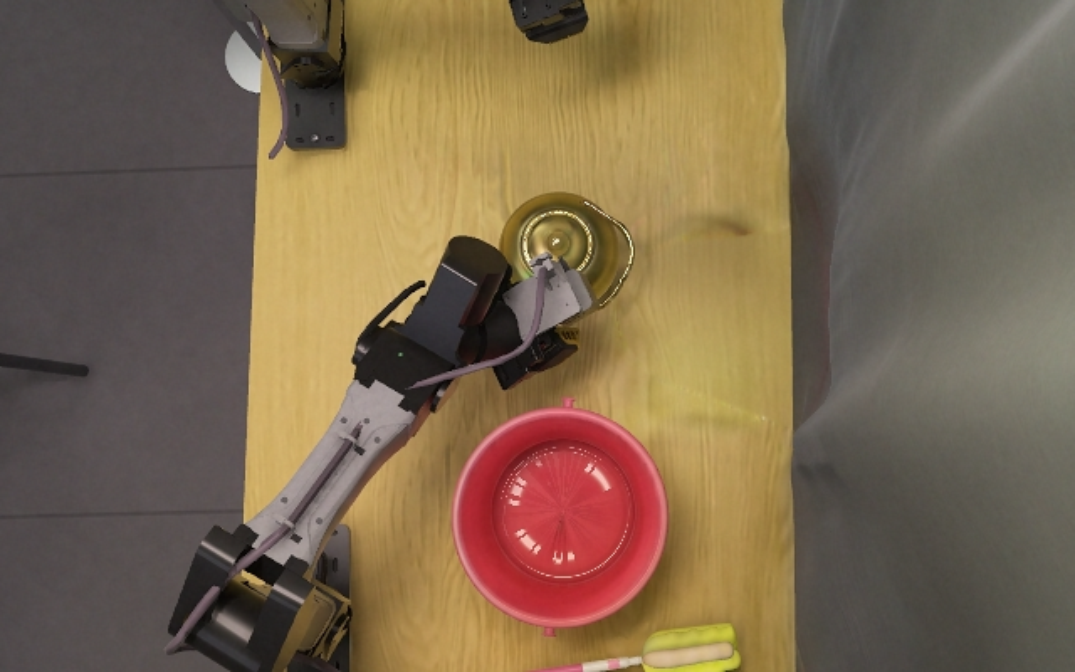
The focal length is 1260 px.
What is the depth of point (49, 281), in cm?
221.4
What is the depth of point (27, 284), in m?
2.215
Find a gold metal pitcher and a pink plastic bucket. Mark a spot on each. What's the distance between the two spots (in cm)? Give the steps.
Gold metal pitcher: pixel (607, 266), depth ≈ 133.8 cm
Pink plastic bucket: pixel (573, 493), depth ≈ 138.5 cm
Offset in the image plane ≈ 24.9 cm
Depth offset = 138.5 - 133.8 = 4.7 cm
Straight-line distance = sqrt(offset in the image plane^2 + depth offset^2) = sqrt(24.9^2 + 4.7^2) = 25.3 cm
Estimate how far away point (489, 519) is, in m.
1.366
